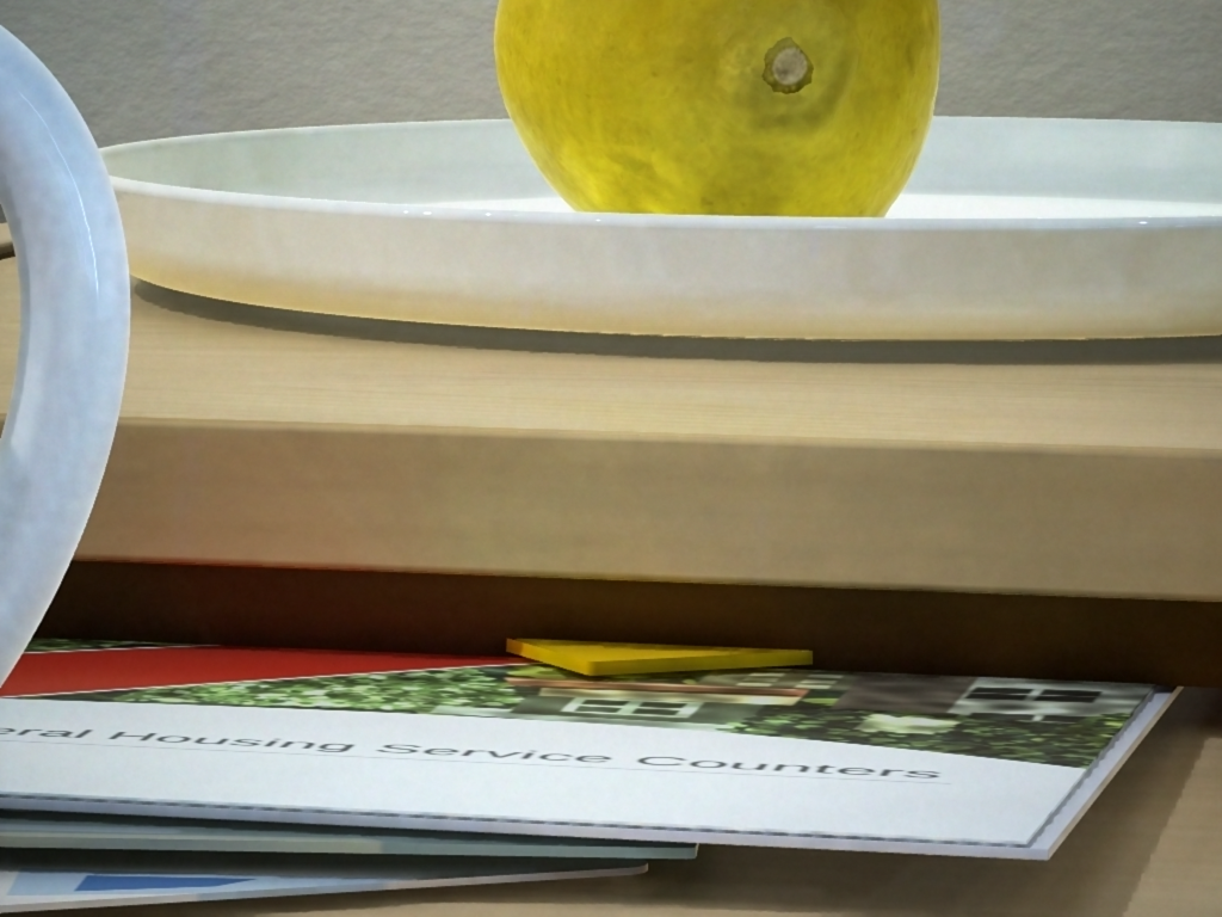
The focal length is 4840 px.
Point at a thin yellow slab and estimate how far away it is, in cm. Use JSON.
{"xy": [606, 658], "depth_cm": 59.1}
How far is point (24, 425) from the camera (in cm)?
34.0
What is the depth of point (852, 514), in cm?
58.9
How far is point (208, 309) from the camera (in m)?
0.75
